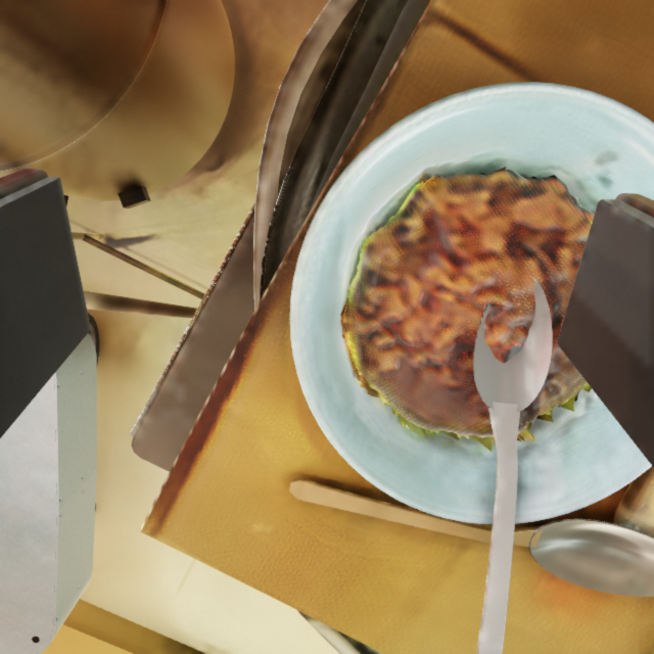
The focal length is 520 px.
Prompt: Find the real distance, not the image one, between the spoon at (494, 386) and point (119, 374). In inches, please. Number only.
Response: 40.7

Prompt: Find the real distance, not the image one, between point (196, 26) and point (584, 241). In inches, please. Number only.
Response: 22.1

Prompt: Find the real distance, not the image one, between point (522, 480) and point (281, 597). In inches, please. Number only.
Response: 5.9

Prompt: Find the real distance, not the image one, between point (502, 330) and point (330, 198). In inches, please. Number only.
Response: 3.8

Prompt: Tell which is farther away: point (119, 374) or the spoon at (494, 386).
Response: point (119, 374)

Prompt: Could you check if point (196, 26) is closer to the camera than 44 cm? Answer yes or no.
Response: no

